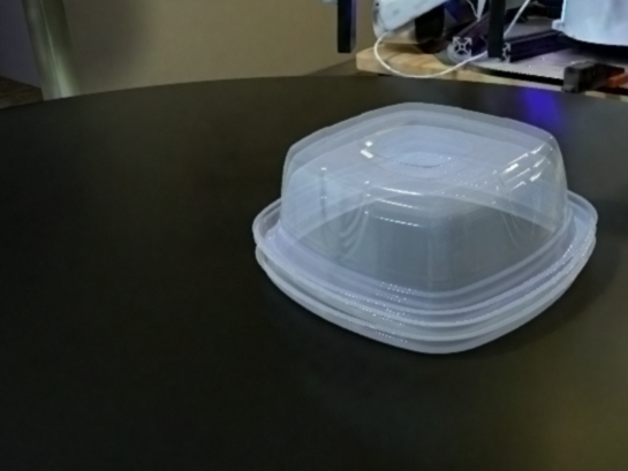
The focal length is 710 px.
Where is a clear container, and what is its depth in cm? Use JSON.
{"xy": [356, 198], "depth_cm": 35.4}
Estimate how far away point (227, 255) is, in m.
0.443
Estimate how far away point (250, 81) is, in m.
0.827
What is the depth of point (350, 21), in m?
0.371
